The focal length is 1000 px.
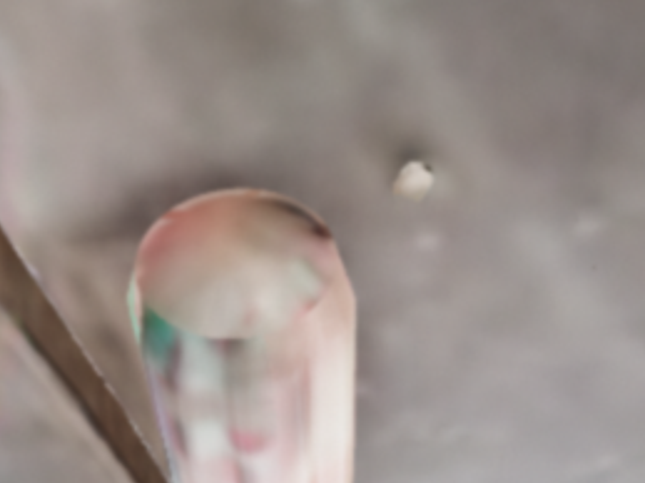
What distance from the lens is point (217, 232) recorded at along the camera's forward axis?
0.318 feet

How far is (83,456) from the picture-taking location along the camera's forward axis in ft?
0.504

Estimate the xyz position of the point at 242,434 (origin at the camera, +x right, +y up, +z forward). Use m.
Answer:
(-0.008, -0.020, 0.100)

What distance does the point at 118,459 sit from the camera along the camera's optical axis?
155 mm

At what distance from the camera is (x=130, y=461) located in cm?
15.9

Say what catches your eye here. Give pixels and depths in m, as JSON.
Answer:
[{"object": "red handled screwdriver", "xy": [272, 419], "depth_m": 0.099}]

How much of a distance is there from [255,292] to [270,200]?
0.041ft

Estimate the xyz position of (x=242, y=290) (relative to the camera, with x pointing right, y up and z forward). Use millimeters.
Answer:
(-7, -5, 92)

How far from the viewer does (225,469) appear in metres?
0.108

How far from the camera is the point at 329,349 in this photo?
99mm

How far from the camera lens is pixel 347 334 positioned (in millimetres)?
100

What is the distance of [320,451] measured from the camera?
11.1 centimetres
